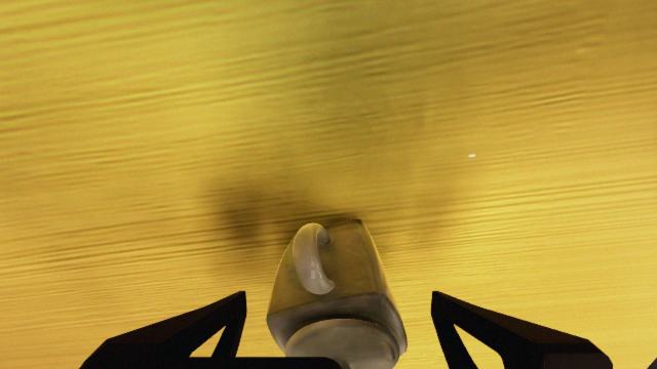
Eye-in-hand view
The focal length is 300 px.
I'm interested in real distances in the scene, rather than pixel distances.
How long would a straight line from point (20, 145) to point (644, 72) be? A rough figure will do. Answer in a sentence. They're about 31 centimeters apart.
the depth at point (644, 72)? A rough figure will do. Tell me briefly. 14 centimeters.
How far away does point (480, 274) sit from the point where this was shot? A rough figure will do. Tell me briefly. Maybe 21 centimeters.
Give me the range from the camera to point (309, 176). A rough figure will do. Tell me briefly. Depth: 17 centimeters.
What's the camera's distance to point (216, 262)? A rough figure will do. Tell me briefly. Roughly 21 centimeters.
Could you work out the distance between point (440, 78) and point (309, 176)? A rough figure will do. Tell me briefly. ~8 centimeters
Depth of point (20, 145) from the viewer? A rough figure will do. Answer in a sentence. The depth is 16 centimeters.
